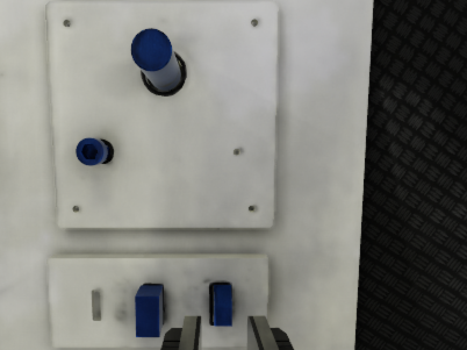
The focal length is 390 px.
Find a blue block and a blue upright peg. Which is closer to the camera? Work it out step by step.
Blue block: at (223, 305), depth ≈ 19.3 cm
Blue upright peg: at (158, 48), depth ≈ 15.1 cm
Comparison: 15.1 < 19.3
Answer: blue upright peg
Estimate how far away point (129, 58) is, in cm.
19.1
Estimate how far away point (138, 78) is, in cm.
19.2
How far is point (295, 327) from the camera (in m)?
0.219
